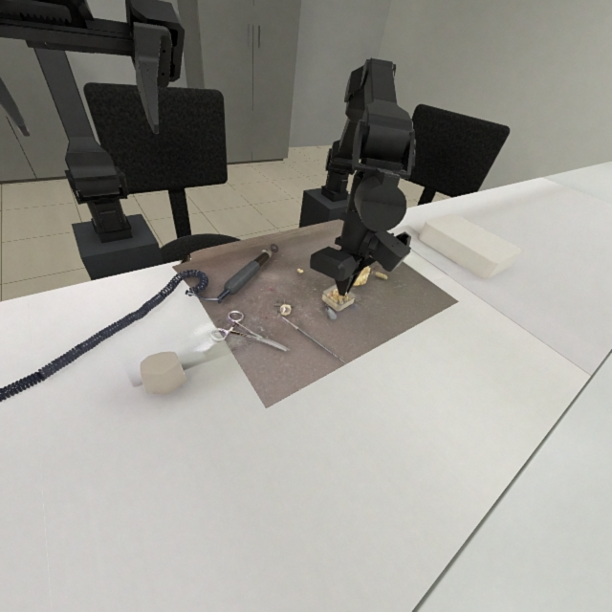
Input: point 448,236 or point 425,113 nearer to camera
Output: point 448,236
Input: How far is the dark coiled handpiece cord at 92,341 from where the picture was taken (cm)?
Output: 41.1
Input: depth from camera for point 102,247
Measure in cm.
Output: 58.9
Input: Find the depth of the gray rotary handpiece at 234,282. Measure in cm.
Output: 51.9
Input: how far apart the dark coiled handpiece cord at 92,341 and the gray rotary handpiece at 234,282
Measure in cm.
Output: 22.6
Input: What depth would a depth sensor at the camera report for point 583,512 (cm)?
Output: 34.8
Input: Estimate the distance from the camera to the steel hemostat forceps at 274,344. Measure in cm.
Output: 45.9
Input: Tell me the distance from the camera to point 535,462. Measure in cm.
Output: 38.5
